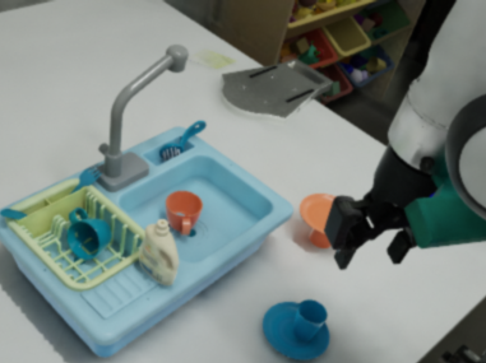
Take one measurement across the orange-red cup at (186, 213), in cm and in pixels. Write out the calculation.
True span ~ 5.4 cm
Edges: (165, 213), (200, 213)
Span in pixels = 200 - 165 = 35 px
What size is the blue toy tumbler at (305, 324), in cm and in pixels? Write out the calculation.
True span ~ 6.0 cm
Edges: (299, 338), (317, 301)
Span in pixels = sqrt((317 - 299)**2 + (338 - 301)**2) = 41 px
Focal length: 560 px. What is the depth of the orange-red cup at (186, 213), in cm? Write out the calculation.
Distance = focal length * true span / span in pixels = 560 * 5.4 / 35 = 86.4 cm
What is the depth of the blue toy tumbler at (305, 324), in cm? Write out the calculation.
Distance = focal length * true span / span in pixels = 560 * 6.0 / 41 = 82.0 cm
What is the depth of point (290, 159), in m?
1.12
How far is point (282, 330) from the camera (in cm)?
82.8
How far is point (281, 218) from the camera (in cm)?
86.0
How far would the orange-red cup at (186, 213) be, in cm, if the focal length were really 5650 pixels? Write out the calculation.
Distance = focal length * true span / span in pixels = 5650 * 5.4 / 35 = 871.7 cm
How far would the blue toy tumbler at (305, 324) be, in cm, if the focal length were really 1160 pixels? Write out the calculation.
Distance = focal length * true span / span in pixels = 1160 * 6.0 / 41 = 169.8 cm
